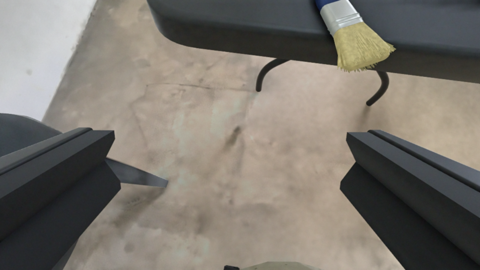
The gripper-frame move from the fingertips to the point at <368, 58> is 10.6 centimeters to the right, 3.4 centimeters up and 11.3 centimeters forward.
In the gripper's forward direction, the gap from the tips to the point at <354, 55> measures 11.6 centimeters.
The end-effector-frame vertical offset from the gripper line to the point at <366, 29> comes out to 5.8 centimeters up.
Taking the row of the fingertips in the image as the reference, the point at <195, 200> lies below it.
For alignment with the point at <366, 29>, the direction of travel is right.
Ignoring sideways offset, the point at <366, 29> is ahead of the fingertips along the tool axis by 13.1 centimeters.
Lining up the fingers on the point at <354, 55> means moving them 9.6 centimeters to the right and 3.7 centimeters up.
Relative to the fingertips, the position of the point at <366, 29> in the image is higher.
